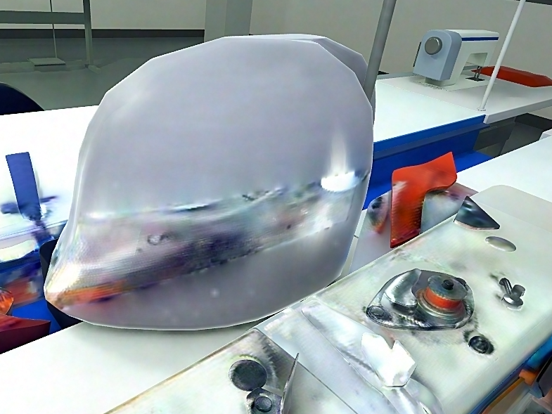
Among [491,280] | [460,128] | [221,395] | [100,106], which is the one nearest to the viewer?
[221,395]

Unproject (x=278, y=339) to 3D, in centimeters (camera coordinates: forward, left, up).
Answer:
(22.4, -0.1, -6.6)

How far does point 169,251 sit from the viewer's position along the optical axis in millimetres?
459

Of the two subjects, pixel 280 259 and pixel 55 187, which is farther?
pixel 55 187

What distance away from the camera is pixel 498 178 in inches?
44.31

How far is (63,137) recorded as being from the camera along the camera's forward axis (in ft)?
3.219

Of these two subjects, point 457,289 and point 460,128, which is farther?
point 460,128

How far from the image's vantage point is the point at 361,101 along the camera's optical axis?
21.07 inches

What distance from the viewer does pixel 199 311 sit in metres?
0.487

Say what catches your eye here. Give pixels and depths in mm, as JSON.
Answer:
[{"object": "white strip", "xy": [320, 342], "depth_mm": 225}, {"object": "large plastic bag", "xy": [204, 174], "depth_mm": 442}, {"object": "orange rag", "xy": [436, 172], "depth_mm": 469}, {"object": "orange bobbin", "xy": [455, 299], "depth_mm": 246}]

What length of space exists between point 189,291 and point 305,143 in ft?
0.652

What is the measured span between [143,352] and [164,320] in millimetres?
43

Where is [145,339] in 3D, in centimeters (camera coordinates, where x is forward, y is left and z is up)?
(49.7, 14.9, -15.1)

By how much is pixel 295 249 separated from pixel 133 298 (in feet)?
0.609

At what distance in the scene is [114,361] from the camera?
463 mm

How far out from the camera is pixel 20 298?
67.8 centimetres

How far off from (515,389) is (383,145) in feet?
3.490

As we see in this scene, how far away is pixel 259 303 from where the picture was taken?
20.25 inches
